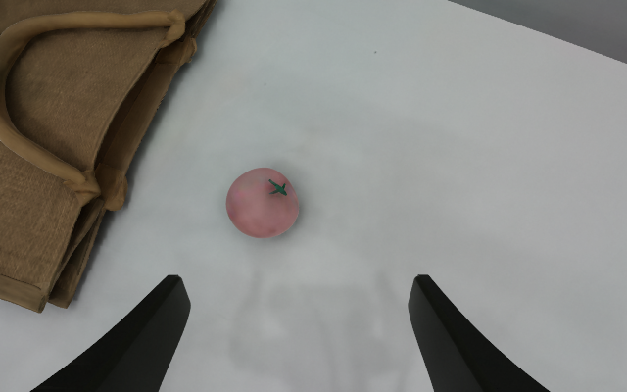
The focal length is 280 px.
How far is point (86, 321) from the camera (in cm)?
24.7
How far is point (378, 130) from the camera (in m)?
0.296
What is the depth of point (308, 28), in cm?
33.3
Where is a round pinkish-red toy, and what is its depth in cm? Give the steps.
Position in the image: (262, 194)
Edge pixels: (245, 172), (277, 235)
Size in pixels = √((277 − 245)² + (235 − 172)²) = 71 px
Actual size ≈ 5.9 cm
Depth = focal length × actual size / size in pixels = 280 × 5.9 / 71 = 23.3 cm
